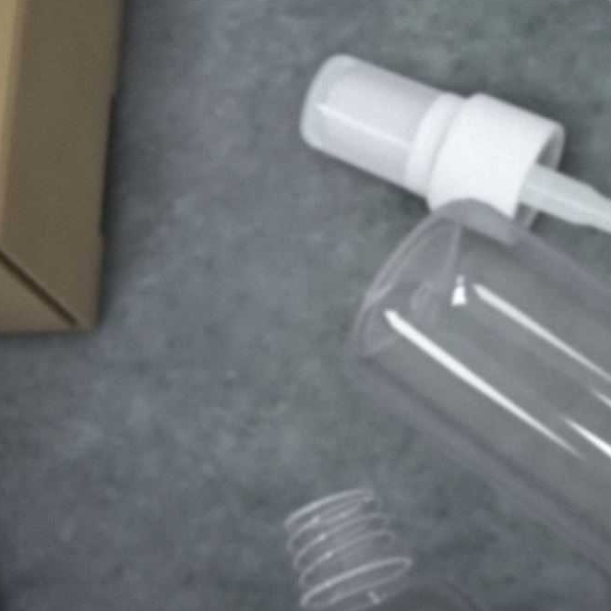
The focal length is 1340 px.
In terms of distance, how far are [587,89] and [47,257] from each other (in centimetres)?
10.7

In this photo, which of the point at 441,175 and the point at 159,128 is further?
the point at 159,128

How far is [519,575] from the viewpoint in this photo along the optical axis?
0.230 metres

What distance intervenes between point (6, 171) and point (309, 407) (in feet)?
0.226

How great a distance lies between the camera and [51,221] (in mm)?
240

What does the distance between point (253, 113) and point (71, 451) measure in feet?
0.248

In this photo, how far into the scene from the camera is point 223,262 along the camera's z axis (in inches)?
10.27

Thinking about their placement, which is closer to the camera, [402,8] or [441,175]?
[441,175]

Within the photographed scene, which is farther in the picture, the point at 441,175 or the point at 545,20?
the point at 545,20

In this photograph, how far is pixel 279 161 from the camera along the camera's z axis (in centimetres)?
26.6

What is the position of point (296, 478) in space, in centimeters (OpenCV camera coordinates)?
(-0.2, 3.1, 24.4)

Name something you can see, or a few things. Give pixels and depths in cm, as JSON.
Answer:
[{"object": "clear bottle", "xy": [572, 415], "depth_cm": 20.0}]

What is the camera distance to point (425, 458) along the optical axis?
240 mm

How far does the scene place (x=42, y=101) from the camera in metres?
0.238

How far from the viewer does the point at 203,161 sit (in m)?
0.269

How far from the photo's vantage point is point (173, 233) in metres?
0.265

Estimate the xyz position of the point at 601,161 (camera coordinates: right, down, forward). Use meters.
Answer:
(0.056, -0.027, 0.253)

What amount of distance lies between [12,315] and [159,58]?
0.209ft
